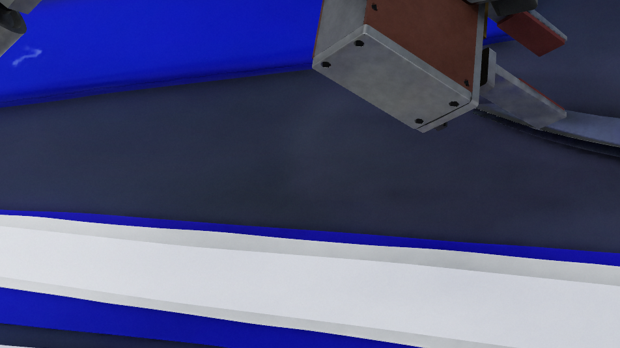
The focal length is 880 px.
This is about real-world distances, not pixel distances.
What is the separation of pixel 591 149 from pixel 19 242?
439mm

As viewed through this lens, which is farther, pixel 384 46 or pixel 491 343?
pixel 491 343

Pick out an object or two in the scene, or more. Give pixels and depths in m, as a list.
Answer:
- long white strip (285,280): 0.627 m
- long blue strip (70,310): 0.662 m

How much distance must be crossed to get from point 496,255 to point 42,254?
0.346 m

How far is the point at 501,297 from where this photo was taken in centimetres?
58.5

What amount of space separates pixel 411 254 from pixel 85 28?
1.185 feet

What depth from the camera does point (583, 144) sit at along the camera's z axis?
62.0cm

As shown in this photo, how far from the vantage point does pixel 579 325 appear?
1.853 feet

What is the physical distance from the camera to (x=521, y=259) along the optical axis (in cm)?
59.5

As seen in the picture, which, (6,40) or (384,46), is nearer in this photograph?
(6,40)

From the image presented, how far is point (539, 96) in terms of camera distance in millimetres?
532

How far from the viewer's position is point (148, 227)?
677mm

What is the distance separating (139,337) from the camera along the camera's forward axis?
2.100 feet

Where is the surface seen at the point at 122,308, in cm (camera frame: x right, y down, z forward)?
(-13.9, 10.0, 65.2)

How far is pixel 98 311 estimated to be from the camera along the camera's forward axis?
0.656m

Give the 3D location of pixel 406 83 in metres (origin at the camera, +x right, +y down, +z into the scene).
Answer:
(0.051, -0.048, 0.464)

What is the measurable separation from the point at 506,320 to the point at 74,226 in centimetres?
33.9

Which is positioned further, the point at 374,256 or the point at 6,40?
the point at 374,256
